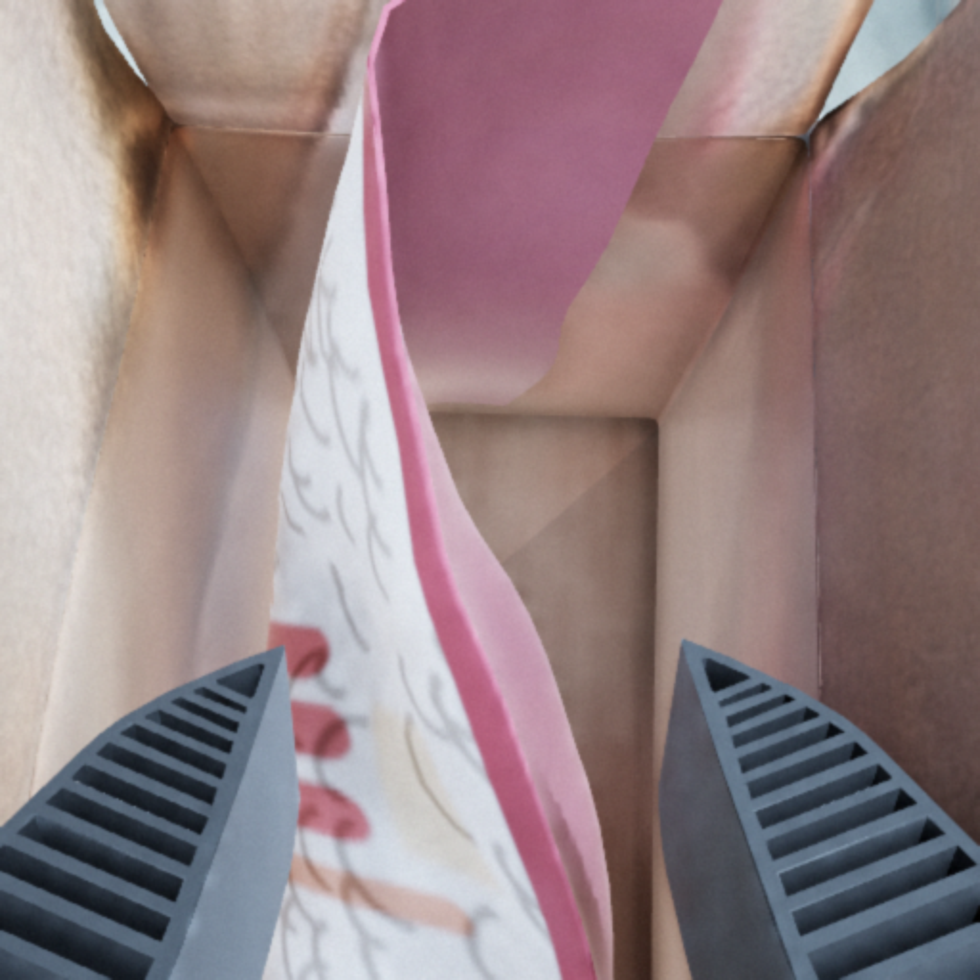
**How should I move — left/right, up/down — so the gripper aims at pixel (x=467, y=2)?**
0.1 centimetres to the left, 7.1 centimetres up

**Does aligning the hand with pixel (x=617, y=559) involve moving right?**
yes

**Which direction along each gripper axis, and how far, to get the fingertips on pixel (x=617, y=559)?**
3.5 centimetres to the right, 7.3 centimetres down, 13.9 centimetres forward

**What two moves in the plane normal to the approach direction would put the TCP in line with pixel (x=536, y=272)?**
0.9 centimetres to the right, 2.7 centimetres up

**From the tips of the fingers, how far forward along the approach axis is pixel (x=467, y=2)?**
4.3 centimetres

